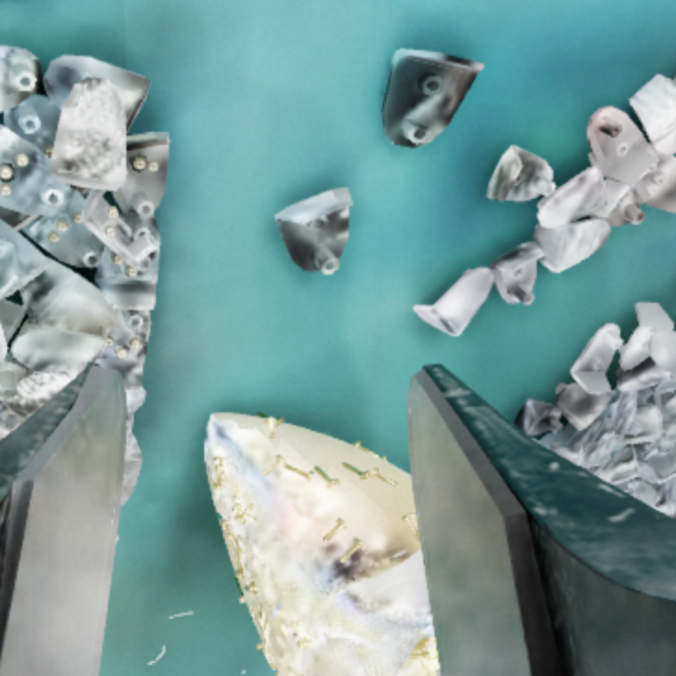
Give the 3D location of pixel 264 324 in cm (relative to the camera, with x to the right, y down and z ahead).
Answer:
(-2.4, -0.5, 31.0)

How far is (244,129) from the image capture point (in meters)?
0.267

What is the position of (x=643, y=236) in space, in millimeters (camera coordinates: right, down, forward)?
(115, -38, 371)

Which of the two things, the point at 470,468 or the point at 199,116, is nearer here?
the point at 470,468

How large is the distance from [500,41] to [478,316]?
0.338 ft

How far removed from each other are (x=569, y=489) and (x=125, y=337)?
208 mm

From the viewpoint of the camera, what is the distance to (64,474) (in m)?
0.107

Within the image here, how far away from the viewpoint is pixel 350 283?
317 mm

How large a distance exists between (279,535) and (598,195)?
0.514ft

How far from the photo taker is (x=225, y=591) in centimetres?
37.8

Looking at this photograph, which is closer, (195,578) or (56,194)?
(56,194)

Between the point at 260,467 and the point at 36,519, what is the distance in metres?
0.218

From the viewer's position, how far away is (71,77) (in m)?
0.228

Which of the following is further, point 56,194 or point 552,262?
point 552,262

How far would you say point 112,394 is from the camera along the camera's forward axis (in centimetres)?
13.9

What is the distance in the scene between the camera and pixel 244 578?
318 millimetres

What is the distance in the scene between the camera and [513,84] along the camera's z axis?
0.991 feet
